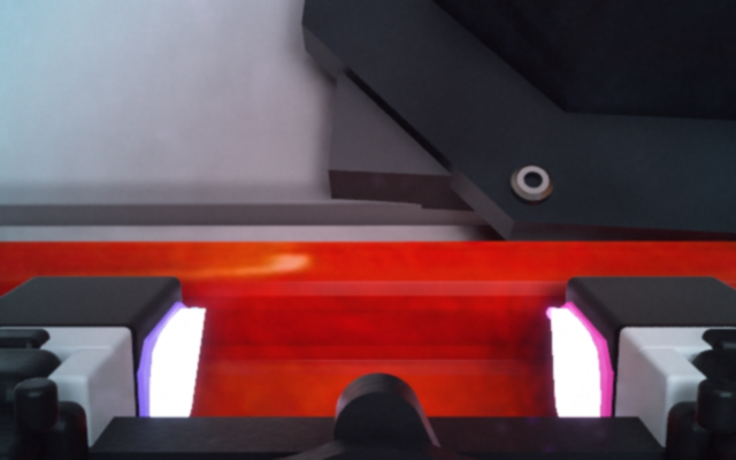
(1) Must the end effector translate rightward to align with pixel [56, 274]? Return a boolean.
Solution: False
